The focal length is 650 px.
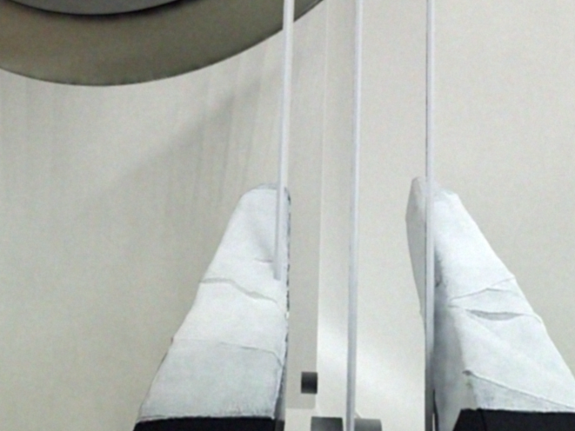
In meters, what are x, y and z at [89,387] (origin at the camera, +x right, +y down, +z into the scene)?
(-0.087, 0.075, 0.283)

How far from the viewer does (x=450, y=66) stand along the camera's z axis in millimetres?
274

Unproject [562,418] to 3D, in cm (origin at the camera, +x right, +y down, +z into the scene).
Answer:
(3.0, 2.2, 7.1)

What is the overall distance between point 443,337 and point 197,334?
34 millimetres

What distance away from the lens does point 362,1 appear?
9.6 centimetres

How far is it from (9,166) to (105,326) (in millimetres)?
89

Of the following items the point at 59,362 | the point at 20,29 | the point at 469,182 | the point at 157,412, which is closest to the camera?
the point at 157,412

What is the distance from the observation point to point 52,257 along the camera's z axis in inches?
11.57

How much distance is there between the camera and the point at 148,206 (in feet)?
0.949

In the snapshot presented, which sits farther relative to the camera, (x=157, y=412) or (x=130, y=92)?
(x=130, y=92)

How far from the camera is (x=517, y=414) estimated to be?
7.1 cm

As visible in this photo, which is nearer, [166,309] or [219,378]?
[219,378]

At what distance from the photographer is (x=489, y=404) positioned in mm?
72

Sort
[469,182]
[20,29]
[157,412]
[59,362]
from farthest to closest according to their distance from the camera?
[20,29] > [59,362] > [469,182] > [157,412]

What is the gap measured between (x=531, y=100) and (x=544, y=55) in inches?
0.77

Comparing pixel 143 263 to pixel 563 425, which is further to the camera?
pixel 143 263

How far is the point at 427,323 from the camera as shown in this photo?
0.088 m

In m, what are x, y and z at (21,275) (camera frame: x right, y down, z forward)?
(-0.121, 0.027, 0.296)

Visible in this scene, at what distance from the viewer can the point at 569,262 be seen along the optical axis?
25.6 cm

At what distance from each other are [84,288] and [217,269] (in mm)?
215

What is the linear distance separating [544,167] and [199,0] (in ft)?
0.540

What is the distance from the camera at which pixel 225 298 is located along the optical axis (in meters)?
0.086
